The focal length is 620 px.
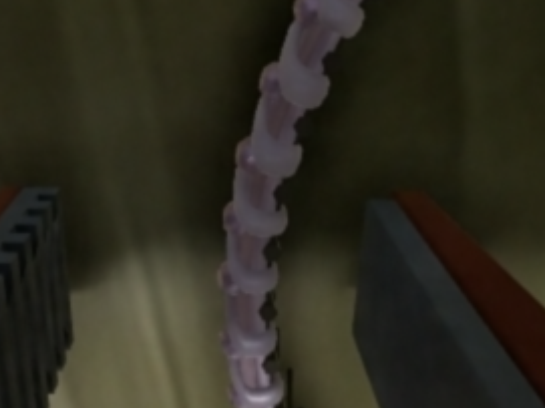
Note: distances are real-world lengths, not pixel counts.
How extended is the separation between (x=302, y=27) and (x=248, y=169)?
0.048 ft

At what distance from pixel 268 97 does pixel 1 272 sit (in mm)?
29

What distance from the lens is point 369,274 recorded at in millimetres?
69

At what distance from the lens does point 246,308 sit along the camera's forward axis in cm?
6.7

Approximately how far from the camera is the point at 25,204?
0.062 metres

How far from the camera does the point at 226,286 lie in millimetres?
66

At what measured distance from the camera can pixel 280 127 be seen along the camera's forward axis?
6.0cm

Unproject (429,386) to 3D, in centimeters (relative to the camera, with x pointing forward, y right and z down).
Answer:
(5.0, 1.2, 1.5)

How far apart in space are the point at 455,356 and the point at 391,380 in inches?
0.66

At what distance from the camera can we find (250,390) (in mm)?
70

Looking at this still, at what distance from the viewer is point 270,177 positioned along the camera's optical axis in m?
0.062

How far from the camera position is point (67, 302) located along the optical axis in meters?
0.071

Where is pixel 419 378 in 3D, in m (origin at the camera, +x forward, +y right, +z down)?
(0.053, 0.012, 0.015)

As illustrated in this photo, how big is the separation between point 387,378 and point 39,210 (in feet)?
0.127
